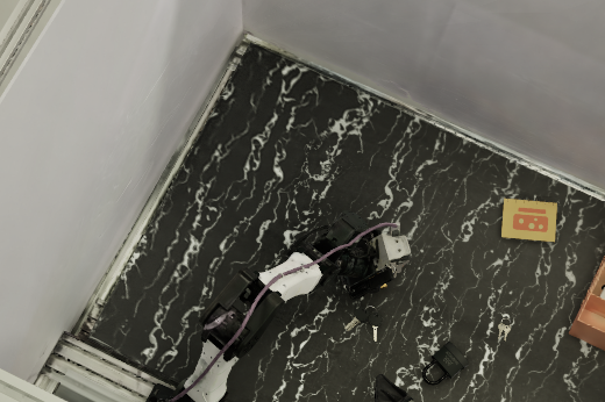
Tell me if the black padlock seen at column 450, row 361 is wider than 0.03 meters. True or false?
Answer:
True.
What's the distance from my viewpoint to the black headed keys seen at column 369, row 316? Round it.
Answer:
2.9 meters.
